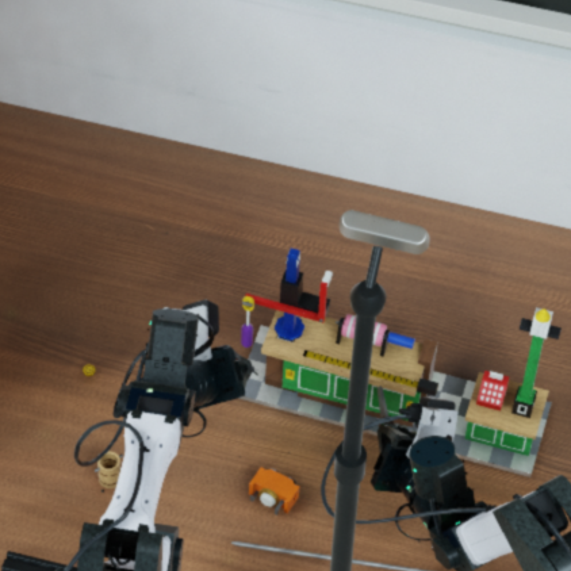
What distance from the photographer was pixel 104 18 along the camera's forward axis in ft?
10.911

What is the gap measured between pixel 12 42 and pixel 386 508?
0.879 meters

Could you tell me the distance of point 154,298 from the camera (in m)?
3.343

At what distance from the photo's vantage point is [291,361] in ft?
10.389

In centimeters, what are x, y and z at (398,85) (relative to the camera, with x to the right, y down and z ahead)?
(15.7, -27.7, 328.1)

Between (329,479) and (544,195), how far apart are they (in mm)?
544

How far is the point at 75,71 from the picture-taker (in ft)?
11.279

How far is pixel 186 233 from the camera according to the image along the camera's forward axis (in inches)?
134.26

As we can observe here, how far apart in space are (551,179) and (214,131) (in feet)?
1.643

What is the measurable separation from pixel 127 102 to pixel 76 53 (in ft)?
0.371

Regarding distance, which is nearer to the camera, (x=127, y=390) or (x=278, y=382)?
(x=127, y=390)

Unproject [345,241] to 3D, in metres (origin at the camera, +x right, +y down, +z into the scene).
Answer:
(0.087, -0.064, 3.411)

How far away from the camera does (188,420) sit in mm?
2808

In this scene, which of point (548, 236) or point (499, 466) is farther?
point (548, 236)

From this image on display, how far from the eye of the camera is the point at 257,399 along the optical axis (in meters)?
3.238

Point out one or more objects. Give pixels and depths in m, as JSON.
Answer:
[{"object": "car", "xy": [275, 483], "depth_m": 3.141}]

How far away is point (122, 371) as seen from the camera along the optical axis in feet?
10.729
